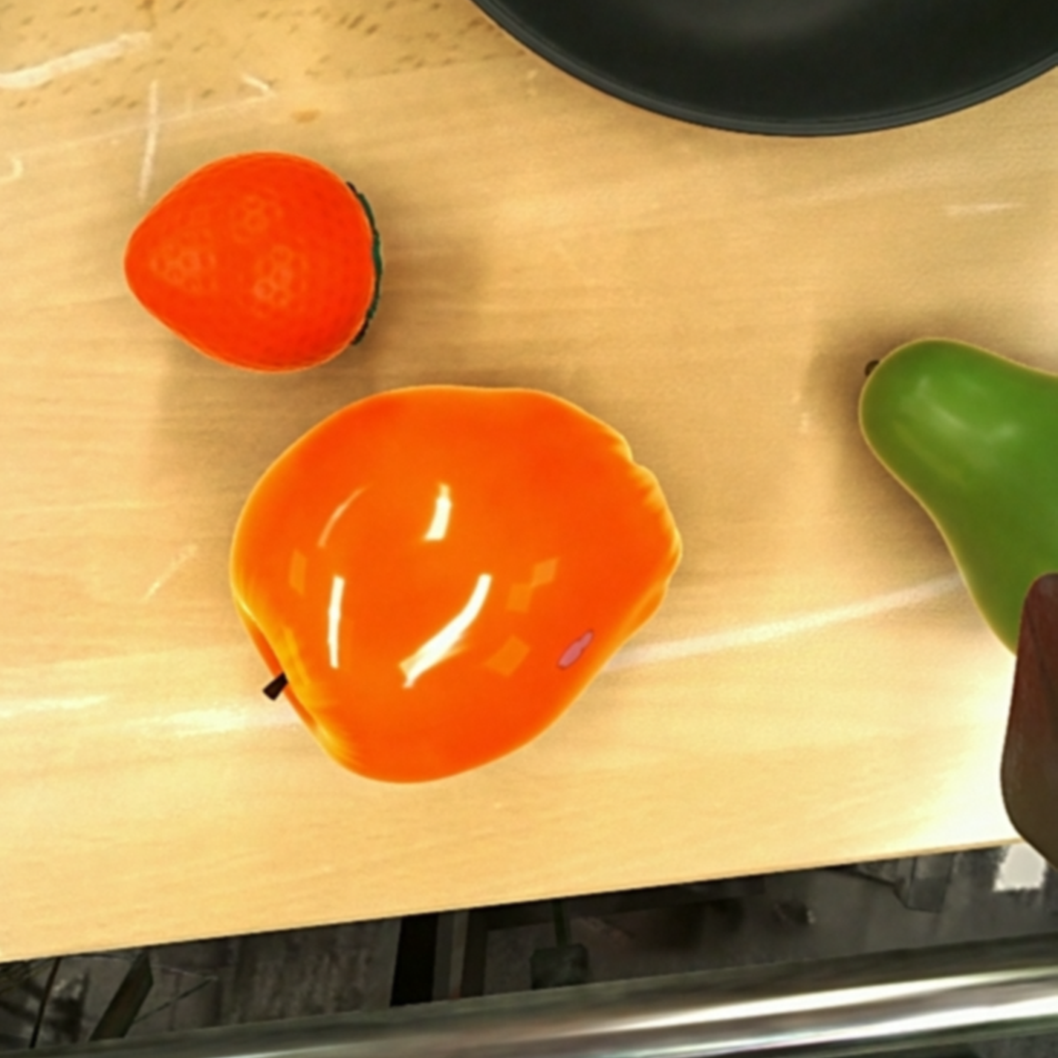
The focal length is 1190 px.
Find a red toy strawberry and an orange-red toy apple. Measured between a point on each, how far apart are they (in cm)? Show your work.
Red toy strawberry: at (242, 257), depth: about 22.9 cm
Orange-red toy apple: at (531, 509), depth: about 21.4 cm
Offset in the image plane: about 7.3 cm
Depth offset = 22.9 - 21.4 = 1.5 cm
Straight-line distance = sqrt(offset in the image plane^2 + depth offset^2) = sqrt(7.3^2 + 1.5^2) = 7.5 cm
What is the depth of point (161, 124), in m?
0.274
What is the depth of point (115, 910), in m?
0.294
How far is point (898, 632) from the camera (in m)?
0.283
